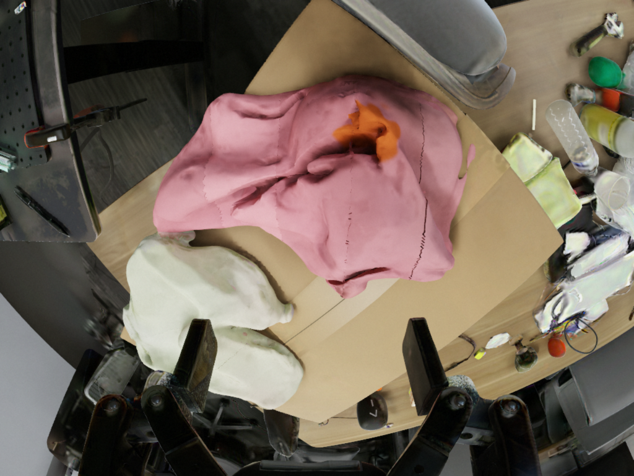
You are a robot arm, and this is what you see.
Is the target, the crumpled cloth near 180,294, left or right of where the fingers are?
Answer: left
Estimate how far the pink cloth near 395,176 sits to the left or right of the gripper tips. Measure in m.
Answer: right by 0.051 m
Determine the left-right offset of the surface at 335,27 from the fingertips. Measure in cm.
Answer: right by 1.7 cm
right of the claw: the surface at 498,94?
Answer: yes
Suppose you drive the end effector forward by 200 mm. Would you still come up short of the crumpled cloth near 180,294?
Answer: no
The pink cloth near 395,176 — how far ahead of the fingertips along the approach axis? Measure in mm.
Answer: 72 mm
